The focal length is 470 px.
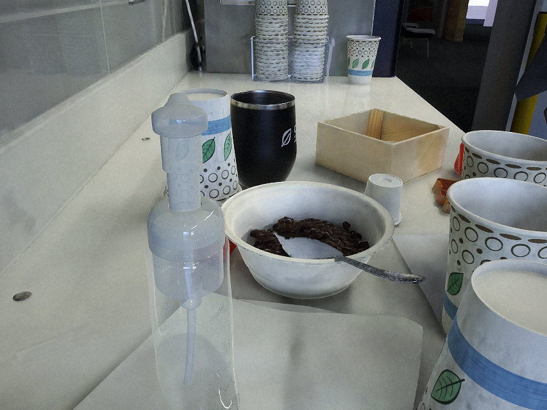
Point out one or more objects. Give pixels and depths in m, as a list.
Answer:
- clear cup holder (293, 61): 1.211 m
- upright paper cup (361, 70): 1.221 m
- clear pump bottle (209, 362): 0.270 m
- wooden box (415, 155): 0.628 m

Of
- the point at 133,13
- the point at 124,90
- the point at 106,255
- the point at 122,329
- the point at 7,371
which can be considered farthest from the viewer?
the point at 133,13

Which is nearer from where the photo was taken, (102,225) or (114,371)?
(114,371)

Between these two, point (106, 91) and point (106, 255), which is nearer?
point (106, 255)

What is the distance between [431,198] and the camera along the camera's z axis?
0.60 meters

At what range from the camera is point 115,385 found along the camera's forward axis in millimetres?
295

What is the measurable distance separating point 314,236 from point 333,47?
982 millimetres

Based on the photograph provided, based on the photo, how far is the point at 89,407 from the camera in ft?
0.92

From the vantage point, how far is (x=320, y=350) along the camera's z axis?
0.33 meters

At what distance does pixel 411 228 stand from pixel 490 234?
229 mm

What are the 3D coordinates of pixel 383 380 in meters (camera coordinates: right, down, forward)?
(0.070, 0.111, 0.298)

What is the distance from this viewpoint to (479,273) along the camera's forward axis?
0.735ft

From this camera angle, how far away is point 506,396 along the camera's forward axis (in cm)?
19.4

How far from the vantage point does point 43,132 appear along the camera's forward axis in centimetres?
50.7

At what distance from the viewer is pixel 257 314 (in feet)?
1.19

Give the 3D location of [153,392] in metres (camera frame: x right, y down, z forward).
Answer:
(-0.075, 0.118, 0.296)

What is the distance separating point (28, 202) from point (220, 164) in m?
0.20

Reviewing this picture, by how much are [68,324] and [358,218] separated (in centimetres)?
27.1
